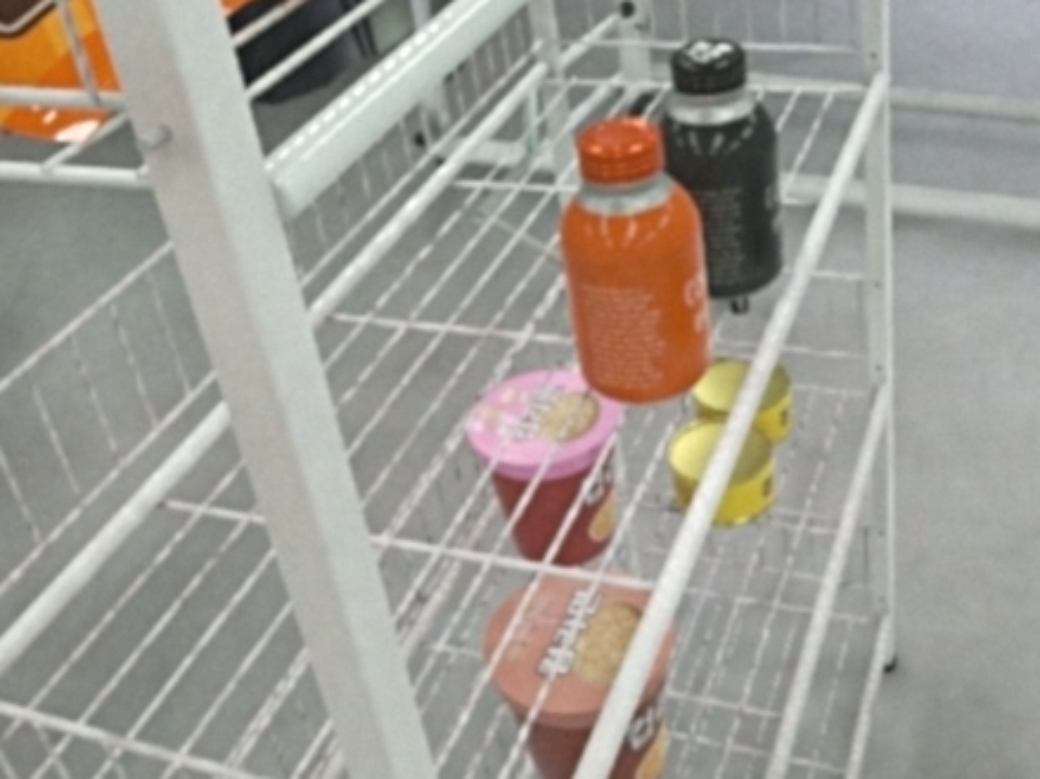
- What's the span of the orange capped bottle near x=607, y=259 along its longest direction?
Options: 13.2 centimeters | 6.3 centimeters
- 13.2 centimeters
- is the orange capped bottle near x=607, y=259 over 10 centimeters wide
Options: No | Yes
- No
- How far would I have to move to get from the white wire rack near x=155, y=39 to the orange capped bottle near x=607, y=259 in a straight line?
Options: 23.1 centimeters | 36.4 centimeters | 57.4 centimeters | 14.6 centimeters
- 36.4 centimeters
